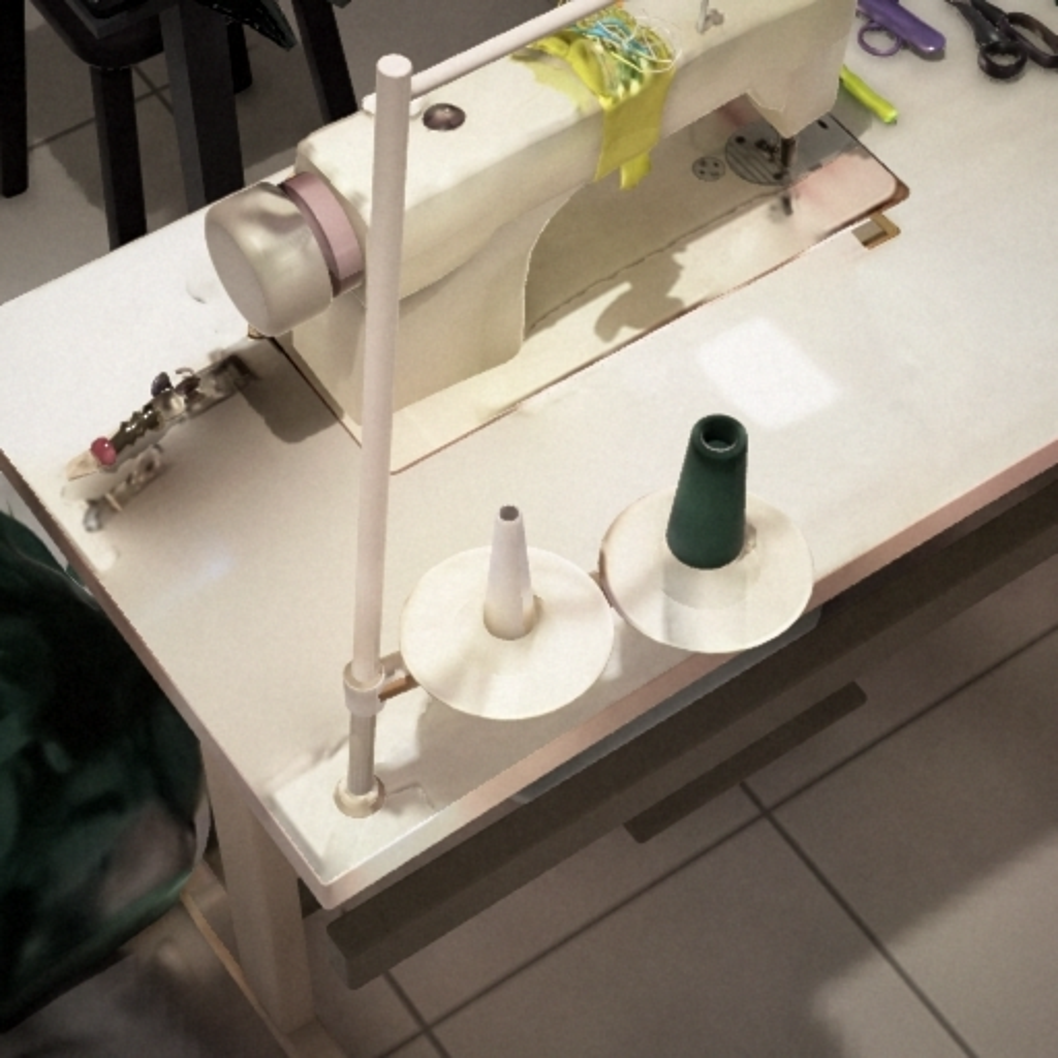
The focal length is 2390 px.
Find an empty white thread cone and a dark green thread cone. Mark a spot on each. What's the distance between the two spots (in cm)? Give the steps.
Empty white thread cone: at (509, 600), depth: about 141.3 cm
Dark green thread cone: at (713, 499), depth: about 142.9 cm
Offset across the image: about 13.6 cm
Depth offset = 142.9 - 141.3 = 1.6 cm
Straight-line distance = sqrt(offset across the image^2 + depth offset^2) = sqrt(13.6^2 + 1.6^2) = 13.7 cm
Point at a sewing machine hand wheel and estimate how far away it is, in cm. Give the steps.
Pixel: (273, 240)
Edge pixels: (235, 194), (300, 324)
Size in pixels = sqrt((300 - 235)^2 + (324 - 194)^2) = 145 px
Actual size: about 9.5 cm
Distance from the camera = focal length * actual size / size in pixels = 2390 * 9.5 / 145 = 156.6 cm
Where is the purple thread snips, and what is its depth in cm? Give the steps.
Pixel: (920, 36)
Edge pixels: (859, 28), (936, 28)
Size in pixels = 936 - 859 = 77 px
Actual size: about 6.3 cm
Distance from the camera = focal length * actual size / size in pixels = 2390 * 6.3 / 77 = 195.5 cm
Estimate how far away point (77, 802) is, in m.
2.218
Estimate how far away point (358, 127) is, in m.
1.591
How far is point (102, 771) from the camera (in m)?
2.237
